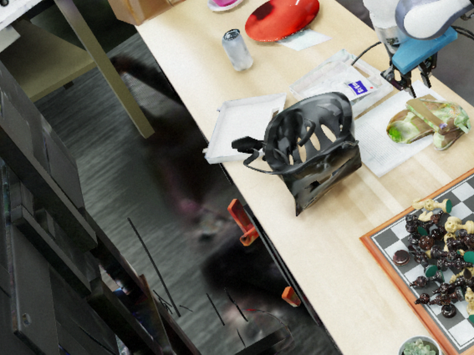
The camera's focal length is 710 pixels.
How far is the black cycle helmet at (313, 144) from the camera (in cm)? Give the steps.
Real span ≈ 23.0 cm
Edges: (270, 174), (353, 118)
Span in the image = sqrt((353 - 270)^2 + (174 - 118)^2) = 100 px
Distance = focal length * real span / span in the image = 710 * 23.0 / 100 = 163.3 cm
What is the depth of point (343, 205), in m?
1.661
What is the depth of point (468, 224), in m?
1.450
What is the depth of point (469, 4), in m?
1.256
